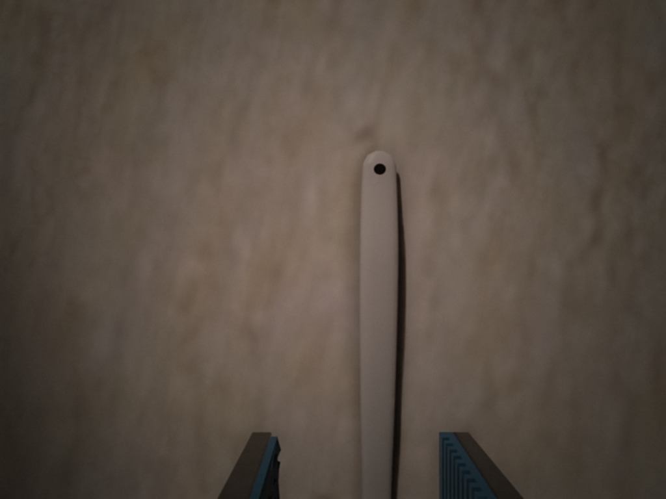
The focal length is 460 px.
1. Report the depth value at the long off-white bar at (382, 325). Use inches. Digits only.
6.3
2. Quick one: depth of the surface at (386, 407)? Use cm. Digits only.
16.1
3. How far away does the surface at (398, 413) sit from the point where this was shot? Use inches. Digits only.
6.6
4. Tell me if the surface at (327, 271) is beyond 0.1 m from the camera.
yes
